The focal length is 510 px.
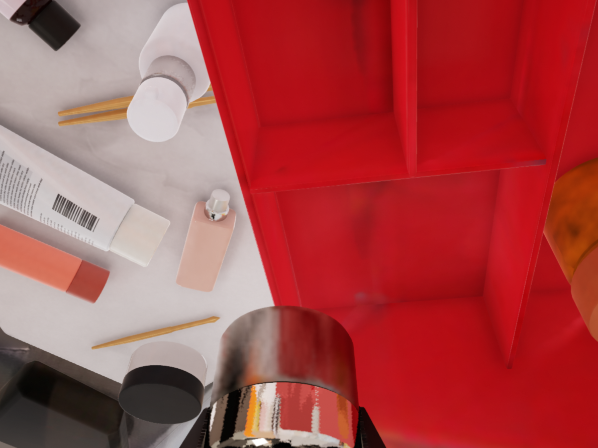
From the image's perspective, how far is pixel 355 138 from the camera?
0.549 ft

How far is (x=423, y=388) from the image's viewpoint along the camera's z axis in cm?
21.0

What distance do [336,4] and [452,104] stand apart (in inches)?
2.08

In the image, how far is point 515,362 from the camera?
213 millimetres

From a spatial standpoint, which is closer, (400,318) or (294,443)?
(294,443)

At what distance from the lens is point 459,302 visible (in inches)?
9.43

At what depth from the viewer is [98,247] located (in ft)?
1.241

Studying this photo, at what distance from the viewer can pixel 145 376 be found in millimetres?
490

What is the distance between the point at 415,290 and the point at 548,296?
6.1 cm

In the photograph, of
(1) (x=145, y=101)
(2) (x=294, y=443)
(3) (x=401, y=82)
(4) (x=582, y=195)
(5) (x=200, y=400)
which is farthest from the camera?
(5) (x=200, y=400)

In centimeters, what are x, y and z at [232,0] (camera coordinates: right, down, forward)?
(-2.0, -6.8, 15.3)

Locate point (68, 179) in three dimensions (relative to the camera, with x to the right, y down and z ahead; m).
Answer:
(-0.161, -0.031, 0.354)

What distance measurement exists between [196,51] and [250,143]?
0.123 meters

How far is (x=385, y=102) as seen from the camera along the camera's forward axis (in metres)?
0.174

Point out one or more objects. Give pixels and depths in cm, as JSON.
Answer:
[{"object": "small pink bottle", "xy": [200, 256], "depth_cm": 40.3}, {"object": "coral tube", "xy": [58, 266], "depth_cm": 41.6}, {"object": "large white tube", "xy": [97, 212], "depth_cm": 36.0}]

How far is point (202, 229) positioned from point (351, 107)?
23.1 cm

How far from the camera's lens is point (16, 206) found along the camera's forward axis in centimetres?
37.2

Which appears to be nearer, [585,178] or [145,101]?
[585,178]
